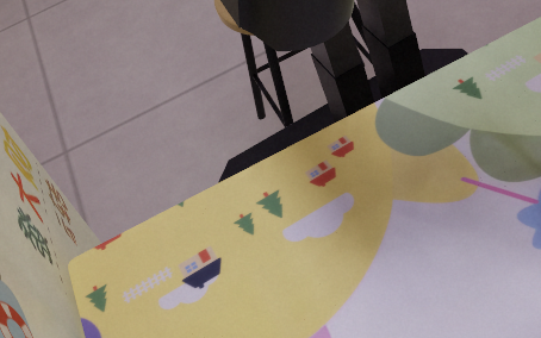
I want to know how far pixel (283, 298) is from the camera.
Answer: 762 millimeters
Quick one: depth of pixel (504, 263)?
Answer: 711 millimeters
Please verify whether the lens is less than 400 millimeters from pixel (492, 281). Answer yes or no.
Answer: No
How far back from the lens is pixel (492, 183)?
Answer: 774 millimeters
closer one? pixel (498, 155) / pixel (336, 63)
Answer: Pixel (498, 155)
